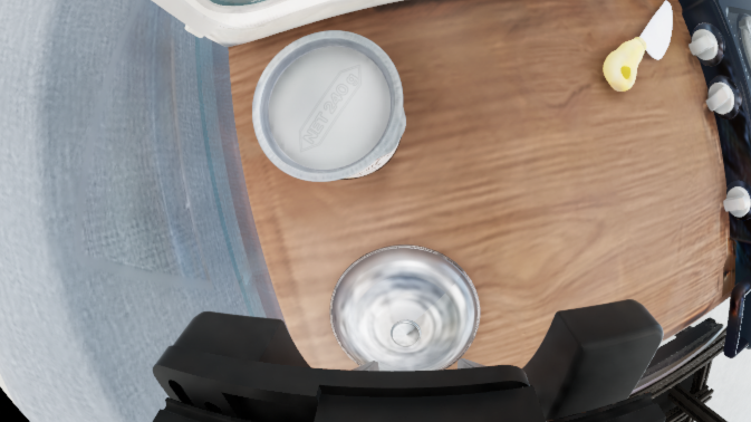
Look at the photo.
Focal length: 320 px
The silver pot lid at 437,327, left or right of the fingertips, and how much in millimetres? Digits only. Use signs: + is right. +12
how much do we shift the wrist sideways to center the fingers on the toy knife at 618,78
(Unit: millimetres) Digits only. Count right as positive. +134
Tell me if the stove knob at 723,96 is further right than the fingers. Yes.
